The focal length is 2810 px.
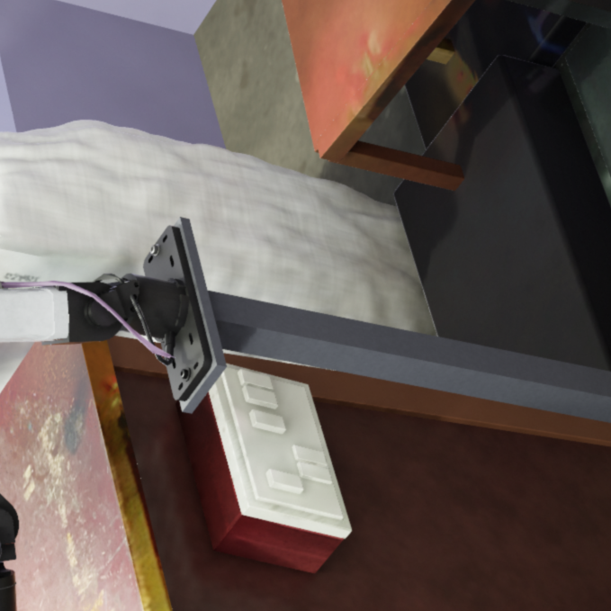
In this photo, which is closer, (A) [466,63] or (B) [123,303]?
(B) [123,303]

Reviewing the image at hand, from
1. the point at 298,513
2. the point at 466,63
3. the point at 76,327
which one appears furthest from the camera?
the point at 466,63

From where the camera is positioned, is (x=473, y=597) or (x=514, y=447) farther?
(x=514, y=447)

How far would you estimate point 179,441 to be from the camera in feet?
10.757

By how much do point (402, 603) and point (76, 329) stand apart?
60.6cm

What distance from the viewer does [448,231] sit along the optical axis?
4321 millimetres

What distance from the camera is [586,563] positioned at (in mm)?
3498

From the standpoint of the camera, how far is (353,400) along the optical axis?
3477 mm

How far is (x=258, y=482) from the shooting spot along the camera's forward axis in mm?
3151

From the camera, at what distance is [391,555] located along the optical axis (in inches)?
130.94

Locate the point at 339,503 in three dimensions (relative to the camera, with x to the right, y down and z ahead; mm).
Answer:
(39, 226, 3205)

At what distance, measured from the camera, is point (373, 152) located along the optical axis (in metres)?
4.233

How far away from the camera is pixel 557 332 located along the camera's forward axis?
13.205ft

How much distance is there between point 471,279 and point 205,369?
4.487ft

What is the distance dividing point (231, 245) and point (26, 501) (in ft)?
3.371

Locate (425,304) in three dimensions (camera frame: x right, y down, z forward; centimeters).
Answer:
(18.8, -0.1, 441.5)

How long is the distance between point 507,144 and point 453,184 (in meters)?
0.131
